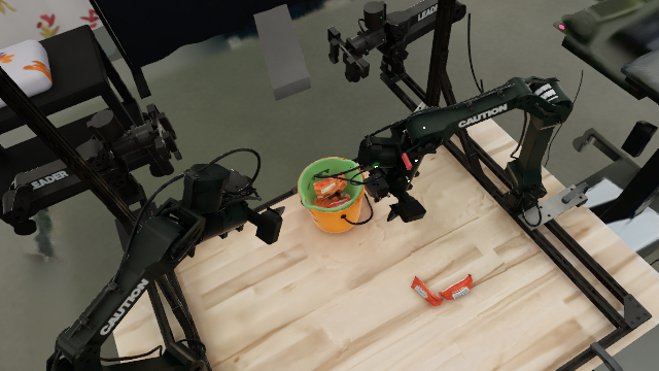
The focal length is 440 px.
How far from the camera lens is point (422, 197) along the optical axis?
48.43 inches

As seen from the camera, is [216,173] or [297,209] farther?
[297,209]

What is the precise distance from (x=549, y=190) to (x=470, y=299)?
15.75 inches

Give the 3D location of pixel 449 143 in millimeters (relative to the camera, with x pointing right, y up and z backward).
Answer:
(357, 124, -1309)

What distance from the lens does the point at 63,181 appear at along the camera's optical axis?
1164mm

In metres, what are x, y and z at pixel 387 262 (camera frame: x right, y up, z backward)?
(0.149, -0.197, -1.129)

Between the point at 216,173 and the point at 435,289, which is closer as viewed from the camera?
the point at 216,173

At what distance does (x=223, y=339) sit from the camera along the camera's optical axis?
1.06 meters

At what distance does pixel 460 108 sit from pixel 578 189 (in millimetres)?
523

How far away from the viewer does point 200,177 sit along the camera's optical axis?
0.67m

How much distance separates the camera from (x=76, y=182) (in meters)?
1.16

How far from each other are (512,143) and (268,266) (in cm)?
79.5

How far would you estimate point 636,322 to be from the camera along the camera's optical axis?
0.96 meters

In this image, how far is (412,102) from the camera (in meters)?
1.41

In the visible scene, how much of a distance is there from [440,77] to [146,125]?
783 mm

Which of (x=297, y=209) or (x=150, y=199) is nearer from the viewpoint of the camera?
(x=150, y=199)

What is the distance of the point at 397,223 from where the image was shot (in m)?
1.19
